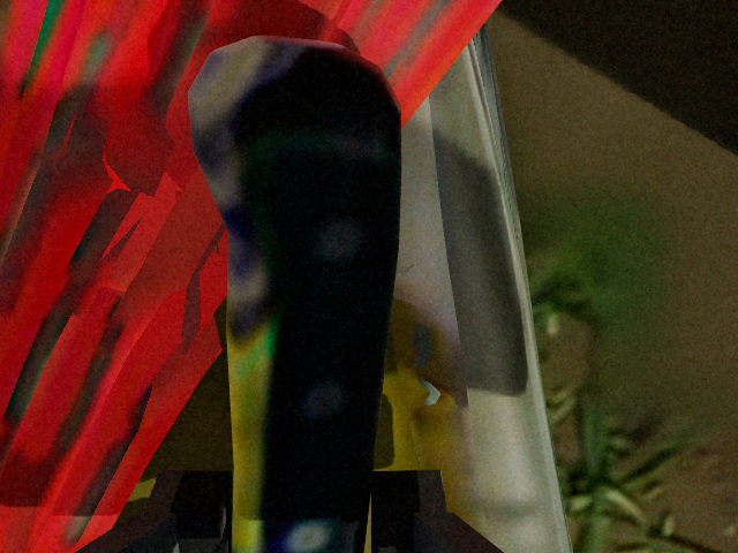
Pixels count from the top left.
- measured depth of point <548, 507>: 20cm
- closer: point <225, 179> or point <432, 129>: point <225, 179>
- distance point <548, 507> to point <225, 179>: 11cm
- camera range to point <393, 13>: 15cm
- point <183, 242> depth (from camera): 17cm
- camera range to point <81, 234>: 16cm
